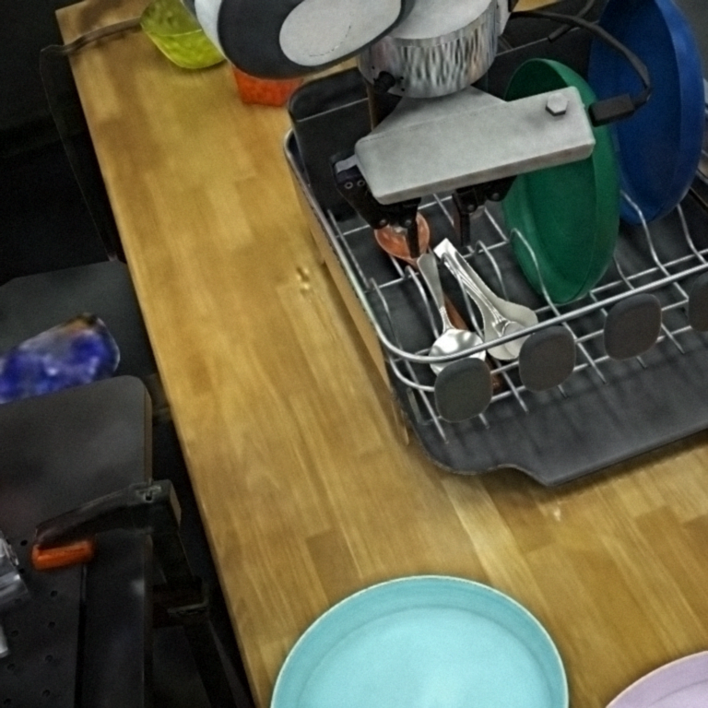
Please tell me the depth of the silver spoon at [427, 265] as seen from the camera. Give it in millimeters.

1001 millimeters

I'd like the distance from the camera to pixel [269, 461]. Give it in millimeters.

965 millimeters

What is the depth separation between pixel [345, 556] and pixel [188, 216], the farther of the two, in millimeters?

345 millimeters

Taking 500 millimeters as the threshold, is pixel [325, 156] beyond it from the camera?

Yes

What depth does the camera see pixel [314, 678] at, in millimeters?

812 millimeters

Tell me how far into the scene pixel [507, 56] sits, measured from the camera. Give it in millimeters.

1047 millimeters

